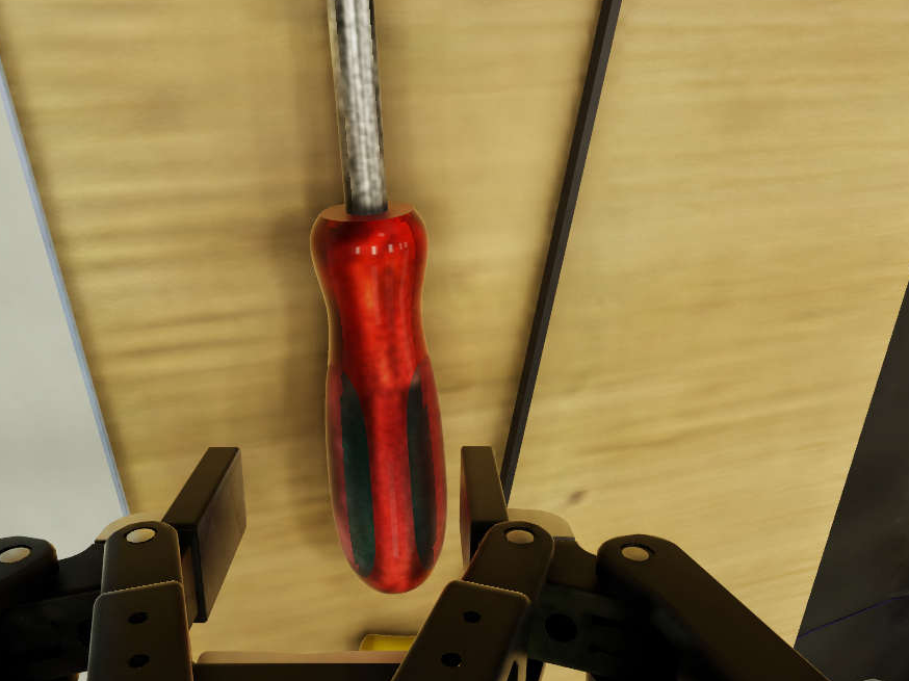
### What is the Euclidean distance from the gripper fingertips to the red screwdriver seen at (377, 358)?
3.1 centimeters

### Follow the gripper's pointing line: does it get within 4 centimeters of point (136, 177)?
no

### How far do the arm's fingertips sit from the yellow hex key seen at (513, 455)?
7.3 centimeters

### L/R offset to point (676, 269) from the tips?
9.6 centimeters to the right

### Self-check: in my camera frame, up or down to aim at point (676, 269)?
up

